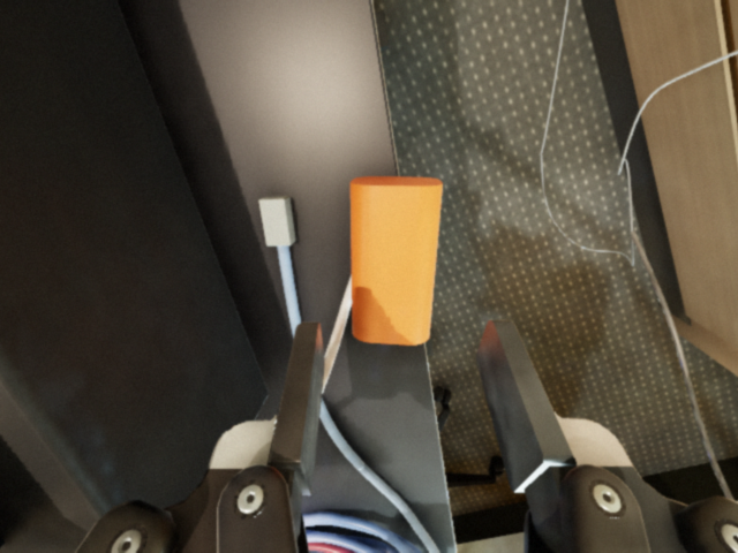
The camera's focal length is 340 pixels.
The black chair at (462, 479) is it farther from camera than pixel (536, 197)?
yes
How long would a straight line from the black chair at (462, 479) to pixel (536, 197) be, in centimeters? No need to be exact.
roughly 91cm
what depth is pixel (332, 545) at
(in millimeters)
roughly 228mm
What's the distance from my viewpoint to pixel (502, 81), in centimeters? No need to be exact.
roughly 75cm
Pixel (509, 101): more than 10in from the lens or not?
yes
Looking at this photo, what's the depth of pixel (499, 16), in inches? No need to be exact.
roughly 28in
